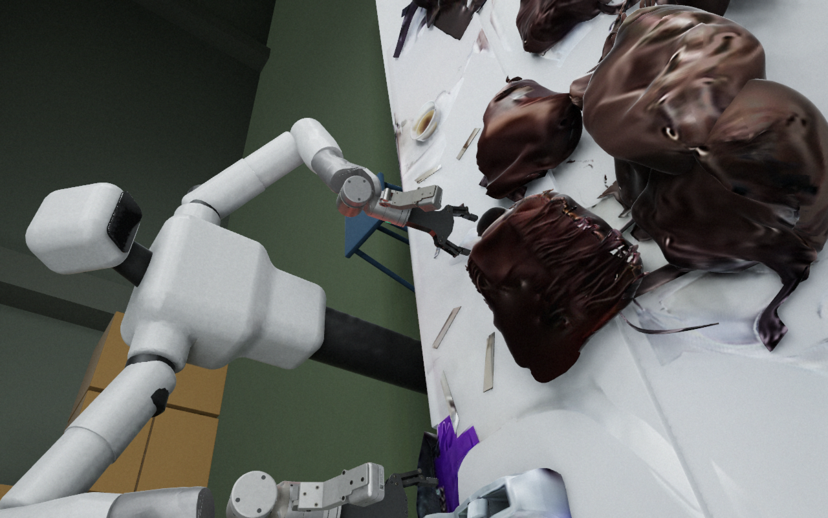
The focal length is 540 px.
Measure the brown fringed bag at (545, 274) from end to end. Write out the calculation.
Actual size: about 27.7 cm
Endpoints: (482, 215), (603, 328)
Size in the image = sqrt((603 - 482)^2 + (328 - 215)^2) = 166 px
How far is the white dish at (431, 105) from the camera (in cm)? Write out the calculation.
Actual size: about 11.6 cm
Endpoints: (417, 139), (435, 102)
Size in the image = sqrt((435 - 417)^2 + (139 - 102)^2) = 41 px
Depth = focal length * actual size / size in the image = 540 * 11.6 / 41 = 152.8 cm
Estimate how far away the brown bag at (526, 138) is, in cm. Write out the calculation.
Actual size: about 22.5 cm
Endpoints: (506, 197), (545, 87)
Size in the image = sqrt((545 - 506)^2 + (197 - 87)^2) = 117 px
Depth = focal length * actual size / size in the image = 540 * 22.5 / 117 = 103.8 cm
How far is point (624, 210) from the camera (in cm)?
90.5
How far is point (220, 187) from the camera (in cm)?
123.3
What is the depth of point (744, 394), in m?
0.658
